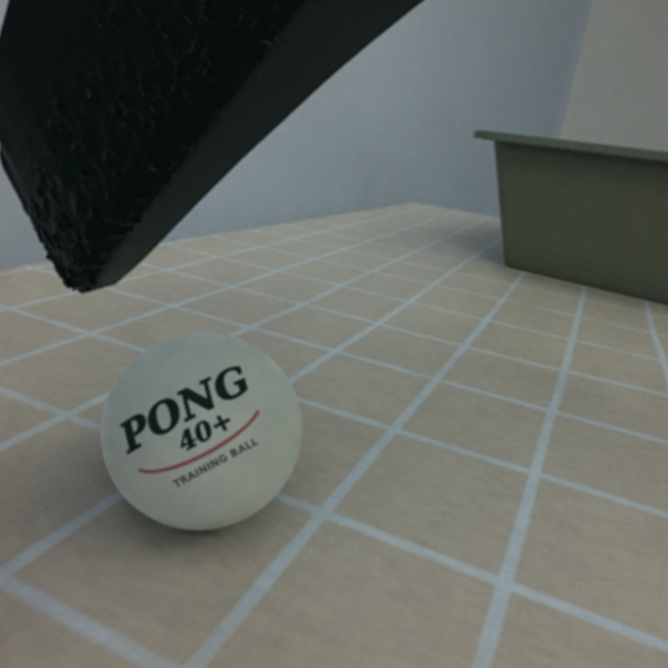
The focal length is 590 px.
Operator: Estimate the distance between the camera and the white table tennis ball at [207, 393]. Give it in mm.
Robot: ~104 mm
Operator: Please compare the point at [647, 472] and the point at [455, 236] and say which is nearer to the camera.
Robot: The point at [647, 472]
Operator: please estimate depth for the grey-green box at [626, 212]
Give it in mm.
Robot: ~372 mm
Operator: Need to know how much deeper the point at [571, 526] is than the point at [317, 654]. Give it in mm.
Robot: ~42 mm
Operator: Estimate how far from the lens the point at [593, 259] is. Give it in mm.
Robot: ~394 mm
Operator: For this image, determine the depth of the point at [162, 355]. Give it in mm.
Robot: ~110 mm
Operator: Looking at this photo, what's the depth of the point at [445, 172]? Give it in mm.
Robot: ~911 mm
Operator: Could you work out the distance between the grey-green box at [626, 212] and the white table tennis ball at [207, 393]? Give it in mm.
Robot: ~349 mm
